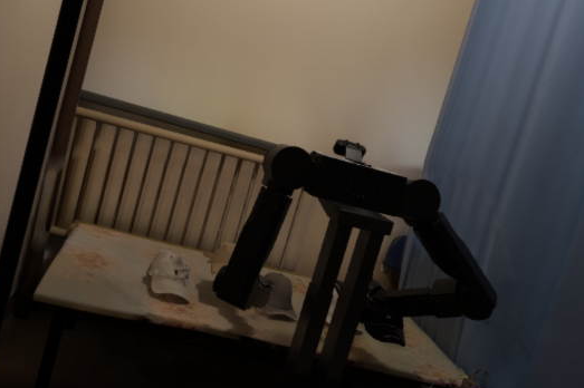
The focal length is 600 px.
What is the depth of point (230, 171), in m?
2.867
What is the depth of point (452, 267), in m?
1.759
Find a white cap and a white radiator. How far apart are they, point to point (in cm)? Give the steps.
White cap: pixel (161, 268), depth ≈ 213.7 cm
White radiator: pixel (142, 217), depth ≈ 285.5 cm
Difference across the image ≈ 23.1 cm
Depth difference = 285.5 - 213.7 = 71.8 cm
Distance = √(difference across the image² + depth difference²) = √(23.1² + 71.8²) = 75.4 cm
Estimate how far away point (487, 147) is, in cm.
237.3
